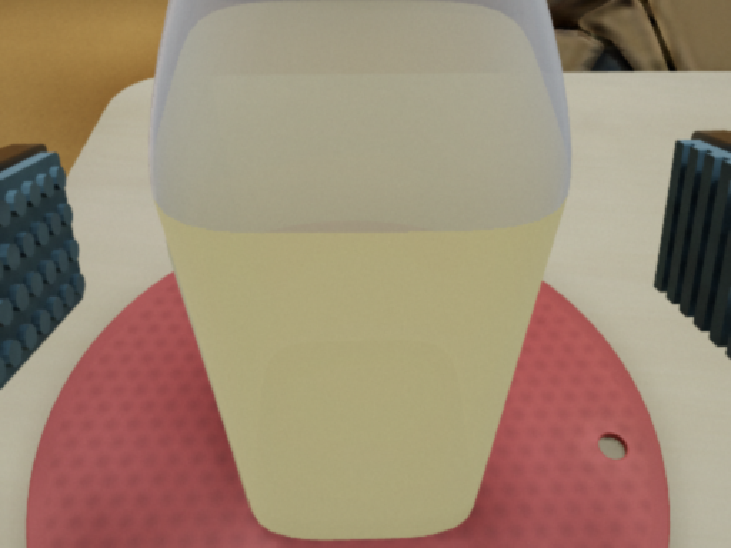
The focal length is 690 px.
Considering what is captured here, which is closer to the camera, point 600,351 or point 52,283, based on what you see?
point 52,283

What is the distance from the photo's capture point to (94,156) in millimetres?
284

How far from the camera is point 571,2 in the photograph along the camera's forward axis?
31.46 inches

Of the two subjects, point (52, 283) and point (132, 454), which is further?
point (132, 454)

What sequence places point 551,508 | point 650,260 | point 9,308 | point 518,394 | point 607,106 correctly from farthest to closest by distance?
1. point 607,106
2. point 650,260
3. point 518,394
4. point 551,508
5. point 9,308

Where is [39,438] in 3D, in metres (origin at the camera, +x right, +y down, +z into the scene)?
(-0.095, 0.048, 0.201)

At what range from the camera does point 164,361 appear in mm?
215

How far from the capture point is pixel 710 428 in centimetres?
20.5

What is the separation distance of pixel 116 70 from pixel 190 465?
0.780 metres

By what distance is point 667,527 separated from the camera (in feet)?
0.598

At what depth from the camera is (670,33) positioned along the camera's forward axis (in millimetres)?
683

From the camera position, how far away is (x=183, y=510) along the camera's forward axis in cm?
18.4

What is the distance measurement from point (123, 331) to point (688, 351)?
0.183 metres

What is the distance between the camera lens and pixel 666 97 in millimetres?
314

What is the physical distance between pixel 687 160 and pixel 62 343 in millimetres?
196

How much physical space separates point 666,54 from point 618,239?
623 mm

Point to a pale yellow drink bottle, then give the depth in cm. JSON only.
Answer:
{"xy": [341, 223], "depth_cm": 8.8}

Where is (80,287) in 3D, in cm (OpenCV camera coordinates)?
(-4.1, 0.2, 9.9)
